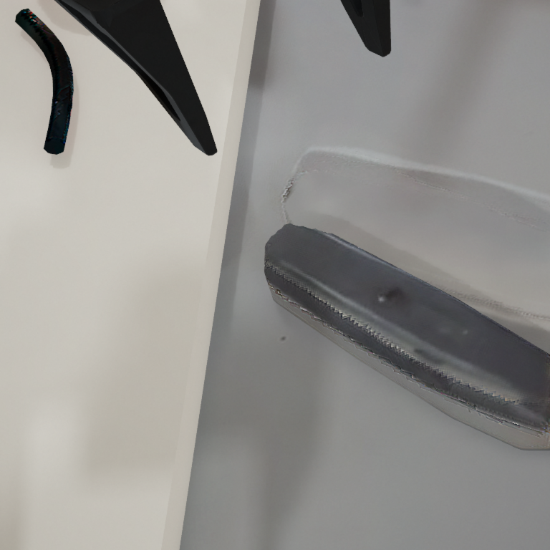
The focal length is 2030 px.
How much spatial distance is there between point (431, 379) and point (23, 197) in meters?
0.20

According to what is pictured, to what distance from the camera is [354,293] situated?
2.309ft

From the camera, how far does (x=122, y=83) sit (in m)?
0.82

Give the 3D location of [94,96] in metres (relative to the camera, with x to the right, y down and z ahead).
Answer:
(-0.073, -0.072, 0.817)

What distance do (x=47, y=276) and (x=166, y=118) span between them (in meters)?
0.09

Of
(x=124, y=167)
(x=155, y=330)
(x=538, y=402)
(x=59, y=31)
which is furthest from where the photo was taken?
(x=59, y=31)

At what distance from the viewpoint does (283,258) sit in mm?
725

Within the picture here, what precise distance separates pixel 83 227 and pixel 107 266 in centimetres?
2.6

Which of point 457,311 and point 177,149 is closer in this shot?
point 457,311

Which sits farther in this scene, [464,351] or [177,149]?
[177,149]

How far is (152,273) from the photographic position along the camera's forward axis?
73.4 centimetres

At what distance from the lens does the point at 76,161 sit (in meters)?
0.79

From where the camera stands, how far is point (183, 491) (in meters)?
0.67

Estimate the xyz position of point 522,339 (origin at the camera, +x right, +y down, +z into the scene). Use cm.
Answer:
(8.2, 2.1, 67.1)

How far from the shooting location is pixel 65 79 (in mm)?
816

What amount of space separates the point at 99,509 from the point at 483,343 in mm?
138

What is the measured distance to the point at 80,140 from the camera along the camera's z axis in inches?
31.44
